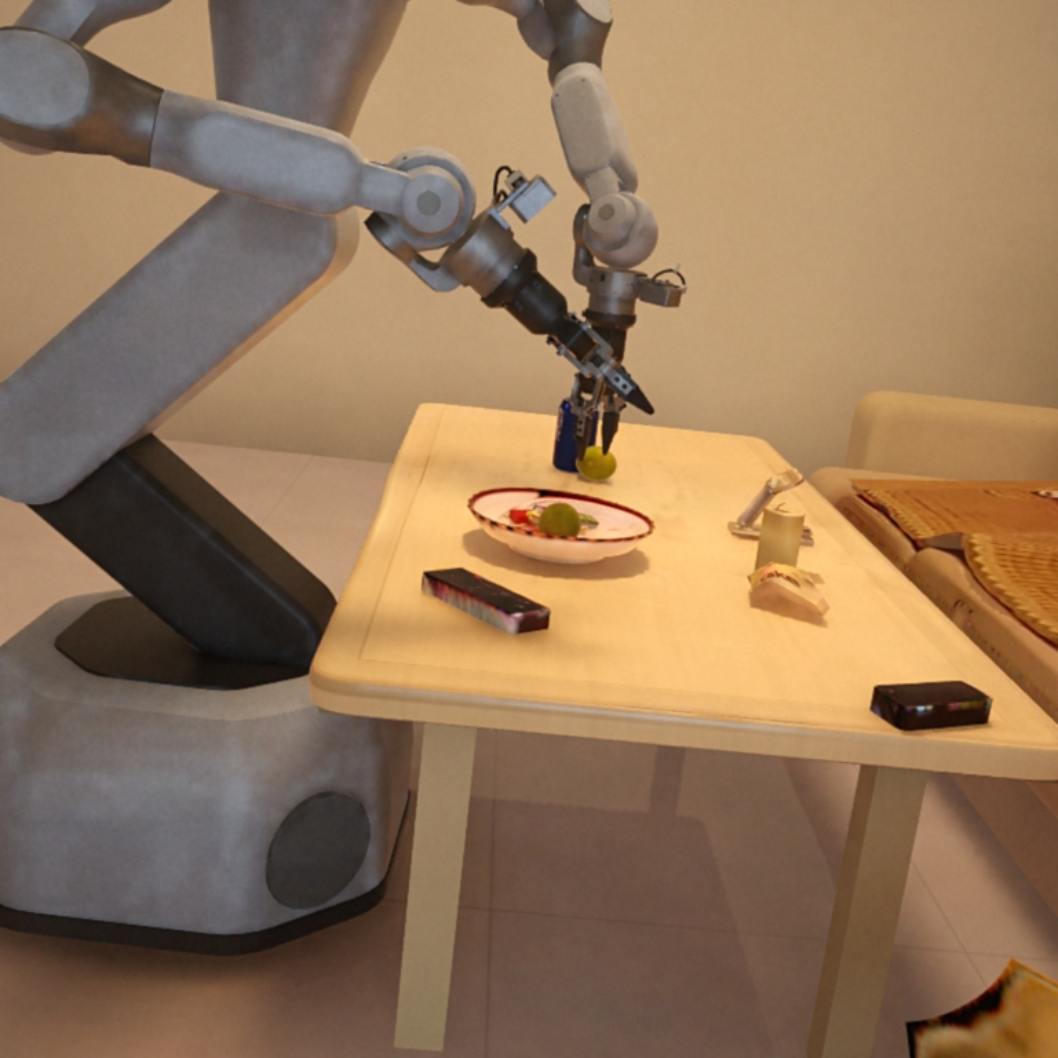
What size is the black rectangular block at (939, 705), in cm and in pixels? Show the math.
Actual size ~ 11.1 cm
Opposite edges: (869, 709), (993, 702)
Apparent size = sqrt((993 - 869)**2 + (709 - 702)**2) = 124 px
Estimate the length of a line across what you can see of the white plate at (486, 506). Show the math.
Actual size ~ 20.5 cm
Opposite edges: (473, 515), (647, 537)
Apparent size = sqrt((647 - 473)**2 + (537 - 515)**2) = 175 px
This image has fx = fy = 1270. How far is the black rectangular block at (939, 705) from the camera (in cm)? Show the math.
Depth = focal length * actual size / apparent size = 1270 * 11.1 / 124 = 113.7 cm
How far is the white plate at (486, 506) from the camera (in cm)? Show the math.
Depth = focal length * actual size / apparent size = 1270 * 20.5 / 175 = 148.8 cm
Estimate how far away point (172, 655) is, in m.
1.505
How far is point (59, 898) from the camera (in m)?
1.377
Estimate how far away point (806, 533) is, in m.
1.714
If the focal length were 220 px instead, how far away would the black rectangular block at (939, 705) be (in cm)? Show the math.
Depth = focal length * actual size / apparent size = 220 * 11.1 / 124 = 19.7 cm
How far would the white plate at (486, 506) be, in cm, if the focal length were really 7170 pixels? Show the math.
Depth = focal length * actual size / apparent size = 7170 * 20.5 / 175 = 839.9 cm
